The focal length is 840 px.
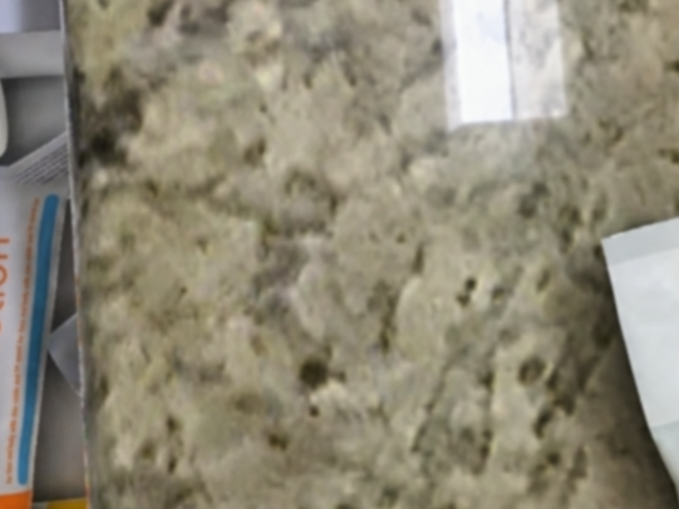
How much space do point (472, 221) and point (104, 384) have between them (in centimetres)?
9.8

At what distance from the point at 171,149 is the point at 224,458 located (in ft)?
0.250

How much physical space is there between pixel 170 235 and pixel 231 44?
0.049 m

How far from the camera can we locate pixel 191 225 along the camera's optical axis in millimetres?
201

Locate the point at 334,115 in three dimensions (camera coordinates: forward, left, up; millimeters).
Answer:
(208, 2, 34)

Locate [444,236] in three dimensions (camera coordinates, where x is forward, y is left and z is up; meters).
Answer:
(0.211, -0.025, 0.004)

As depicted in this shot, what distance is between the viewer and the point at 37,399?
292mm

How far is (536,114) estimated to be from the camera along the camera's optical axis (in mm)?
215

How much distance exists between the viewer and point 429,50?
212 millimetres

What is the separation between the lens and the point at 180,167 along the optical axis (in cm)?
20.2

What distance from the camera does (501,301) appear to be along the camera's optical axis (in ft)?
0.696

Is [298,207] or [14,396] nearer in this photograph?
[298,207]

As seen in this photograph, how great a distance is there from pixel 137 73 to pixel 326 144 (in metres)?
0.050

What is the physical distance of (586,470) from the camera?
21.4 cm

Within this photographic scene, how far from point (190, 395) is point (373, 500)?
0.167 ft

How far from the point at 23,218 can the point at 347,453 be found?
0.523ft

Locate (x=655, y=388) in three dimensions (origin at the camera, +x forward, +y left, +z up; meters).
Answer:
(0.196, -0.069, -0.029)

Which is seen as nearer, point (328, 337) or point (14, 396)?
point (328, 337)

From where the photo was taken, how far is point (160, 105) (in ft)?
0.660

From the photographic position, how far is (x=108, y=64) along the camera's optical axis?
0.200 metres
